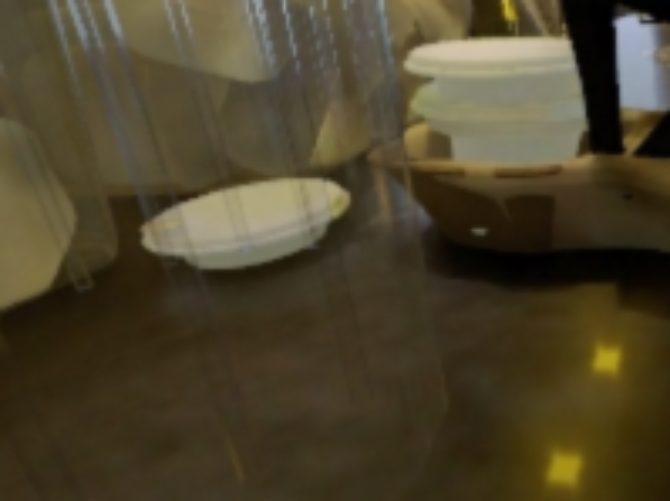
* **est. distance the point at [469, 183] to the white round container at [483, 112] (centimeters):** 2.8
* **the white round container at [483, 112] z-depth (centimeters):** 21.3
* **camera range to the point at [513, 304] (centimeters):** 19.4
